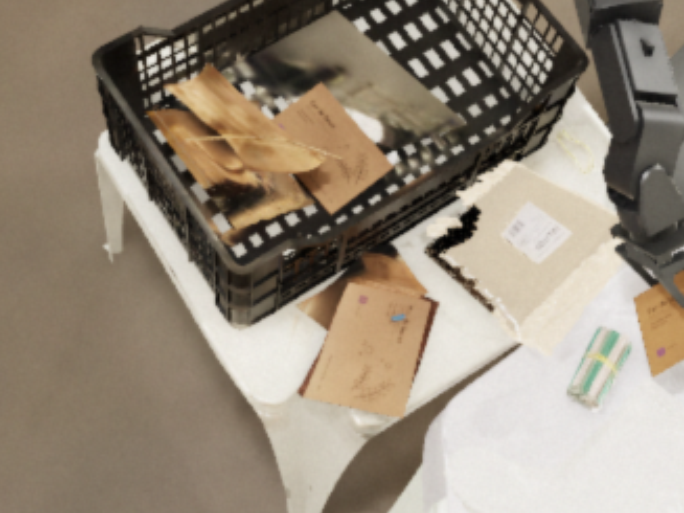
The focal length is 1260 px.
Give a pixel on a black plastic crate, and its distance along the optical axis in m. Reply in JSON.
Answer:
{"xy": [275, 45], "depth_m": 1.946}

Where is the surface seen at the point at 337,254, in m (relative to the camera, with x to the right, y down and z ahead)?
(-0.006, -0.003, 1.757)

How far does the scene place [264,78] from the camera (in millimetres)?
1925

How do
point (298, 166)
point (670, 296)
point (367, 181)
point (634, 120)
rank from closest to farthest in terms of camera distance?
point (634, 120)
point (670, 296)
point (298, 166)
point (367, 181)

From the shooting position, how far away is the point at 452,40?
77.85 inches

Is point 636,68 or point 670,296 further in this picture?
point 670,296

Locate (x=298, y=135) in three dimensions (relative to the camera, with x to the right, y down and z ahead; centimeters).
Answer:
(-6.6, -18.3, 189.6)

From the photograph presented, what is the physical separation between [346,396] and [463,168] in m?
0.358

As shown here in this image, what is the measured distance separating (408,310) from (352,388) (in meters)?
0.140

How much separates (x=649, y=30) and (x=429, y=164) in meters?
0.471

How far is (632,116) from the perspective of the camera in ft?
4.762

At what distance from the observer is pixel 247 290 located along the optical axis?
5.383ft

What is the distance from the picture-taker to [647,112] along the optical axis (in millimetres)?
1452

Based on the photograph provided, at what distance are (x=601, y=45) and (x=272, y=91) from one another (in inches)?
22.90

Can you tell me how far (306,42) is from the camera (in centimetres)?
195.2

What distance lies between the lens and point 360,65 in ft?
6.384

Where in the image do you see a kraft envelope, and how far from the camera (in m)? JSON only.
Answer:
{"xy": [668, 342], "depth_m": 1.616}

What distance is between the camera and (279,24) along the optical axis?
1901 millimetres

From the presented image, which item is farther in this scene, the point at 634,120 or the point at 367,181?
the point at 367,181
